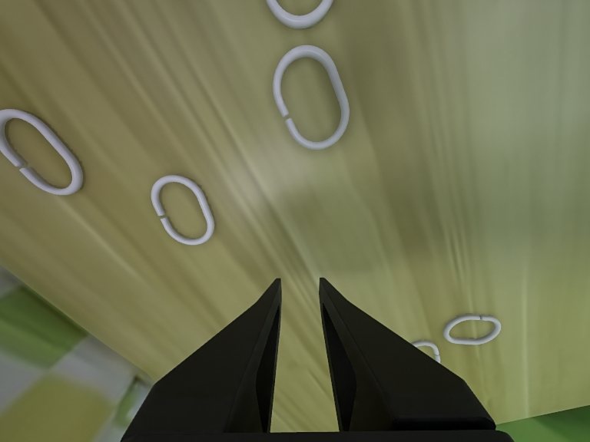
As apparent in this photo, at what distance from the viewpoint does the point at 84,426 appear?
16.1 cm

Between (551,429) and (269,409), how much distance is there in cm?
43.8

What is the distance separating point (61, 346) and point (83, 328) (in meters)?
0.018

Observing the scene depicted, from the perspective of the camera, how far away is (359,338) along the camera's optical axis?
52 mm

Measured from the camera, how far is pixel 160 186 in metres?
0.125

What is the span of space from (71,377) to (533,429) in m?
0.557

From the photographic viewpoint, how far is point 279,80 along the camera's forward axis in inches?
4.05

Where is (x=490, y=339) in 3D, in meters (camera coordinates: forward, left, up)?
(0.183, -0.201, -0.122)

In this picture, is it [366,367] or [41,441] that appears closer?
[366,367]

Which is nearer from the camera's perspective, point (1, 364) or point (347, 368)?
point (347, 368)

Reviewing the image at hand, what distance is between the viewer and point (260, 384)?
0.250ft

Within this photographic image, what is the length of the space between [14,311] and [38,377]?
6.1 cm

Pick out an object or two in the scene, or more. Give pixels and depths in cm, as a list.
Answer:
- white plastic ring (209, 222): 13.4 cm

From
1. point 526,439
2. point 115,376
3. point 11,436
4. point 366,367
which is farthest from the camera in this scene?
point 526,439

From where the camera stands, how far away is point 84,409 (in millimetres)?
165

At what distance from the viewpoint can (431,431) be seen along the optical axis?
0.101 feet

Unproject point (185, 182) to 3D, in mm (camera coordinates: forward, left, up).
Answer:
(123, 76, 27)

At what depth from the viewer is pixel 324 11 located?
92 mm
